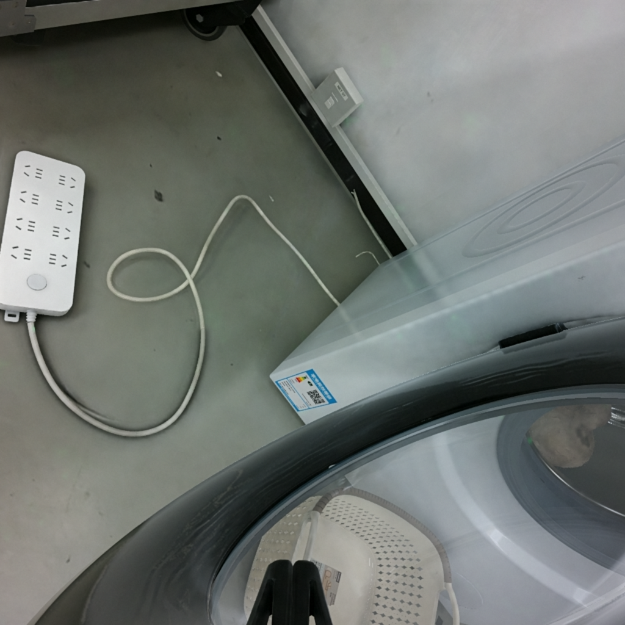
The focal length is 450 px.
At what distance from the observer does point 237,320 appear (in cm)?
79.9

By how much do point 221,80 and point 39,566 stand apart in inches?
35.80

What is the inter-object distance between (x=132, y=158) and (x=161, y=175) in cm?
5.3

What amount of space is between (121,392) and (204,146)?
500mm

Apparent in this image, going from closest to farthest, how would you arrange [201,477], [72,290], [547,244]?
[547,244], [72,290], [201,477]

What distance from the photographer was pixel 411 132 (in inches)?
38.02

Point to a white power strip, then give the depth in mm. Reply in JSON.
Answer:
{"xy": [27, 231], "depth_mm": 606}

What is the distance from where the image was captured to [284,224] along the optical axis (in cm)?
94.3

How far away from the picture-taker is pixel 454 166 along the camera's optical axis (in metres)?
0.952

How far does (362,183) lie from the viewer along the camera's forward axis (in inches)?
42.44

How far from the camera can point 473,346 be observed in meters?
0.500

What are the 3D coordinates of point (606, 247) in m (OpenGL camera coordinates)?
(0.247, 0.055, -0.379)

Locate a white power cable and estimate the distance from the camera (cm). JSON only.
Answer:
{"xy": [108, 281], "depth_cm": 67.0}

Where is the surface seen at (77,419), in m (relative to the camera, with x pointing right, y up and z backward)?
(-0.311, -0.142, -0.597)

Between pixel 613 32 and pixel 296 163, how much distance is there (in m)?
0.609

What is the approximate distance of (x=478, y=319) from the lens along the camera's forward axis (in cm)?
47.8

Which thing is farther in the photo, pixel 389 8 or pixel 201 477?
pixel 389 8

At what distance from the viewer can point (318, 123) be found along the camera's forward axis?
106.1 cm

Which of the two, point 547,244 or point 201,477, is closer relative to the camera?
point 547,244
